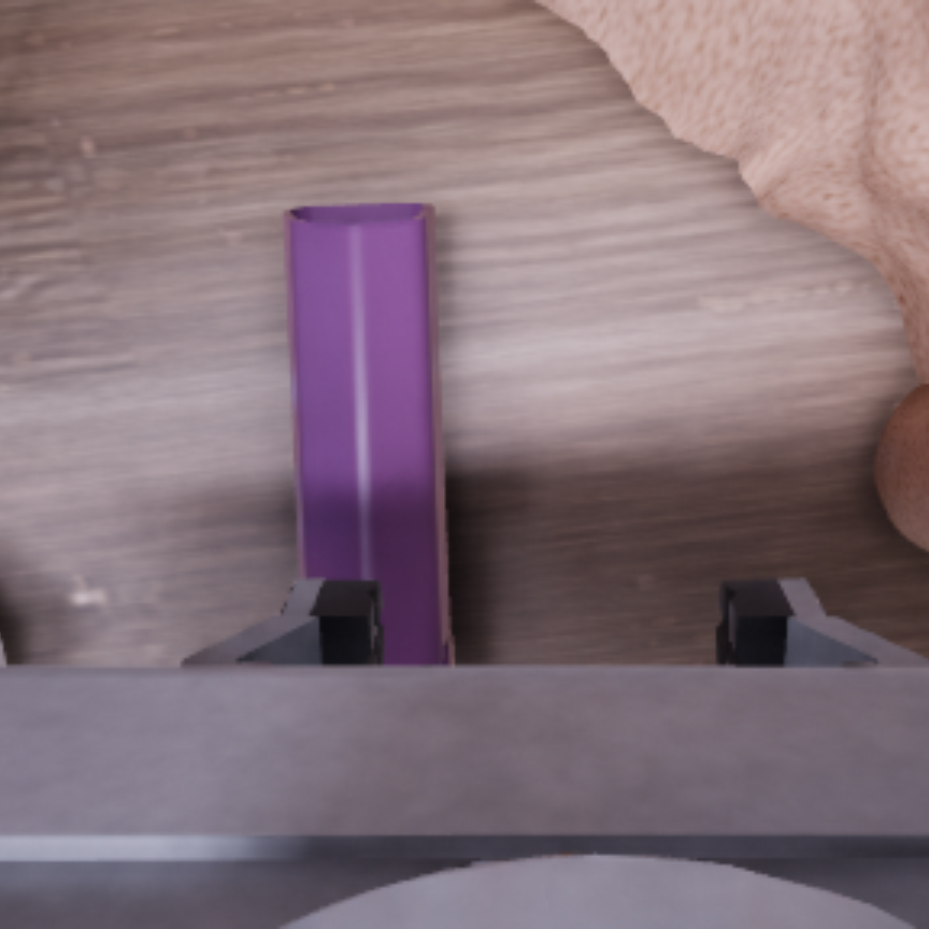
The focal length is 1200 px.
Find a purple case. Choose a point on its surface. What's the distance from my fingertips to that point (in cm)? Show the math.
Where the fingertips would meet: at (550, 613), depth ≈ 21.2 cm
Purple case: at (379, 485), depth ≈ 28.9 cm
Forward = object depth − fingertip depth = 28.9 − 21.2 = 7.7 cm
Right of the fingertips ≈ -3.9 cm
Down from the fingertips ≈ -2.1 cm
Distance = √(forward² + right² + down²) = √(7.7² + (-3.9)² + (-2.1)²) = 8.9 cm
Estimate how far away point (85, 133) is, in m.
0.311
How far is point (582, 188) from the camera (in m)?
0.312
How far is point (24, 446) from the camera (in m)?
0.317
